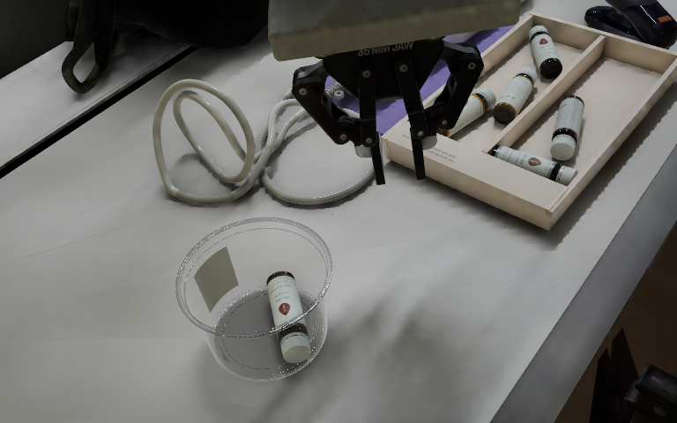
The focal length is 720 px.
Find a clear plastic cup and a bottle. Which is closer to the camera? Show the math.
Clear plastic cup: pixel (272, 245), depth: about 58.7 cm
Bottle: pixel (553, 68), depth: about 78.0 cm
Comparison: 58.7 < 78.0
Closer to the camera: clear plastic cup
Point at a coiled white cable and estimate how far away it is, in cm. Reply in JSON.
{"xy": [249, 159], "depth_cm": 68.0}
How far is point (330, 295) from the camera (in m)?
0.606
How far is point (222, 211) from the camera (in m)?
0.694
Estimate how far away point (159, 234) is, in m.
0.678
